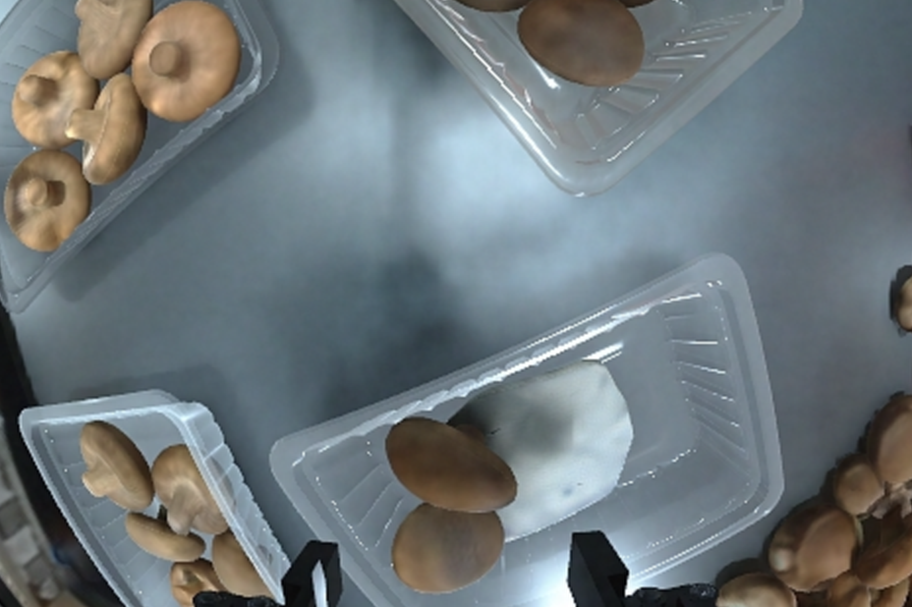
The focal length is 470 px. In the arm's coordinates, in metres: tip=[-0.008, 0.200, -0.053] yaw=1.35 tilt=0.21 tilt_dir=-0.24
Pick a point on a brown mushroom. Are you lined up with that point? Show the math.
Brown mushroom: at (443, 464)
Going straight down, the gripper lands at: (456, 467)
Offset right in the picture ≈ -0.004 m
Offset up in the picture ≈ 0.001 m
Picture right, in the arm's axes = (cos(yaw), sin(yaw)) = (cos(1.35), sin(1.35)) = (0.219, 0.976)
Picture up, in the arm's axes = (-sin(yaw), cos(yaw)) = (-0.976, 0.219)
Move = offset right * picture right + offset up * picture up = -0.004 * (0.219, 0.976) + 0.001 * (-0.976, 0.219) = (-0.002, -0.004) m
New position = tip + move = (-0.008, 0.200) + (-0.002, -0.004) = (-0.010, 0.196) m
Distance to move = sqrt((-0.002)^2 + (-0.004)^2) = 0.004 m
Lined up (within 0.02 m)? 0.004 < 0.02, so yes
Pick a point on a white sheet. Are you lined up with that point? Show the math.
White sheet: at (545, 441)
Going straight down, the gripper lands at: (456, 467)
Offset right in the picture ≈ 0.033 m
Offset up in the picture ≈ -0.008 m (as if seen from straight overhead; perspective puts the point's pixel above the landing spot)
Picture right, in the arm's axes = (cos(yaw), sin(yaw)) = (cos(1.35), sin(1.35)) = (0.219, 0.976)
Picture up, in the arm's axes = (-sin(yaw), cos(yaw)) = (-0.976, 0.219)
Move = offset right * picture right + offset up * picture up = 0.033 * (0.219, 0.976) + (-0.008) * (-0.976, 0.219) = (0.015, 0.030) m
New position = tip + move = (-0.008, 0.200) + (0.015, 0.030) = (0.007, 0.230) m
Distance to move = sqrt(0.015^2 + 0.030^2) = 0.034 m
Lined up (within 0.02 m)? 0.034 >= 0.02, so no
